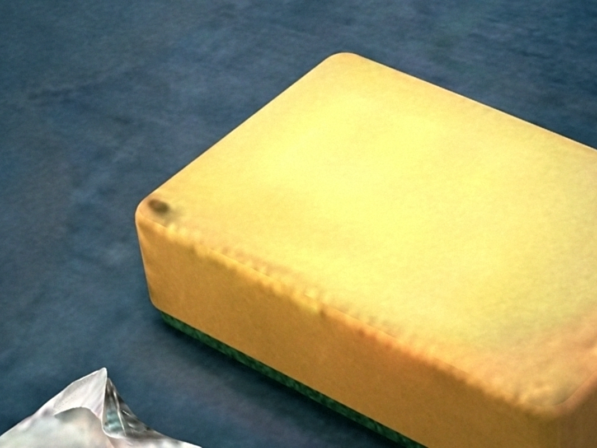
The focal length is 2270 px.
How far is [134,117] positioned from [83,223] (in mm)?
40

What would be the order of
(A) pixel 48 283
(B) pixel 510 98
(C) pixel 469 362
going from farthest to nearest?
(B) pixel 510 98 > (A) pixel 48 283 > (C) pixel 469 362

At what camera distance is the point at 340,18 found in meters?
0.56

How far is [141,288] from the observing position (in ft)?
1.60

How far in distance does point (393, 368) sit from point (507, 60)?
0.443ft

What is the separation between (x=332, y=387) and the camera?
1.457 feet

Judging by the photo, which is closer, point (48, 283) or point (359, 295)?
point (359, 295)

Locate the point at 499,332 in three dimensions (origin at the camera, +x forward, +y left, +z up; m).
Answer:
(0.419, -0.037, -0.020)

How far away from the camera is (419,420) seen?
430mm

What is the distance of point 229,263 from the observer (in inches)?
17.54

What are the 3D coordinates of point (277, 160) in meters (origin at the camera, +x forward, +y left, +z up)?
(0.467, 0.004, 0.013)

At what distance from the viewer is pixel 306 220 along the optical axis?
17.74 inches

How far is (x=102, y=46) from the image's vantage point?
562 mm

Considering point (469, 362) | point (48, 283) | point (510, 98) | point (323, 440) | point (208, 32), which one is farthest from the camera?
point (208, 32)

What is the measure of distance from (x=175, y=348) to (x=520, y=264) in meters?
0.08

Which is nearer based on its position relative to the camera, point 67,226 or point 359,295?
point 359,295

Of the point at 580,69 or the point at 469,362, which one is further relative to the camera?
the point at 580,69

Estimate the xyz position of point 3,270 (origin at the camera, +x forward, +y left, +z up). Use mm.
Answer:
(498, 65, -10)

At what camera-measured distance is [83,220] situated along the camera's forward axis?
0.51 metres

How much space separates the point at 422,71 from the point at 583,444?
149 millimetres

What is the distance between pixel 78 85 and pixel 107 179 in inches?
1.57

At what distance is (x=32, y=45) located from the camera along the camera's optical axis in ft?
1.86

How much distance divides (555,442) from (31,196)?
0.16m
